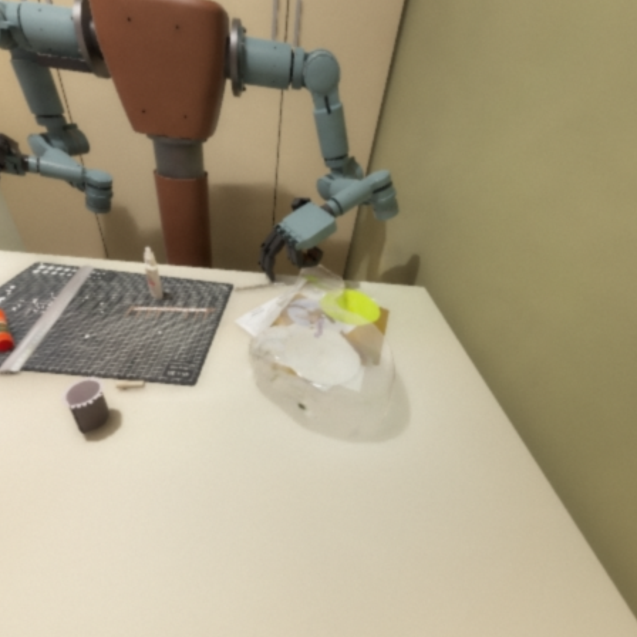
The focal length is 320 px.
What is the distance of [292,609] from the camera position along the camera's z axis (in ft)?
1.13

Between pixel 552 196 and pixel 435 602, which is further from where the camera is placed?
pixel 552 196

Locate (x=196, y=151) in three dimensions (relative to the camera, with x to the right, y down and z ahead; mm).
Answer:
(-352, -492, 875)

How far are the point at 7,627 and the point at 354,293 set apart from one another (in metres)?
0.70

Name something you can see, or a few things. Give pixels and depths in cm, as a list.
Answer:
- clear plastic bag [306, 366]: 48.5 cm
- black cutting mat [138, 339]: 57.7 cm
- silver ruler [19, 353]: 50.8 cm

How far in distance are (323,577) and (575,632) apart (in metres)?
0.27

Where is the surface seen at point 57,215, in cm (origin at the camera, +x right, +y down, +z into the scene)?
(-123.5, -50.2, 143.4)

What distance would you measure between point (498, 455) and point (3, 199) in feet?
6.72

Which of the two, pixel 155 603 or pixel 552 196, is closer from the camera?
pixel 155 603

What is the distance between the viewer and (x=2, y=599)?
31.4 centimetres

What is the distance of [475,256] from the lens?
2.256 ft

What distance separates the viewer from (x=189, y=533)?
376 mm

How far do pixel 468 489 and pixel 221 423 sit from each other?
1.180ft

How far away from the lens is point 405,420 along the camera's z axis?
53.8 cm

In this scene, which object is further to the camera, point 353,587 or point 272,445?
point 272,445

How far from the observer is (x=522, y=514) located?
0.45m

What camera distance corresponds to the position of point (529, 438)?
21.59 inches

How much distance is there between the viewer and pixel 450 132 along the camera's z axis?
0.79 meters
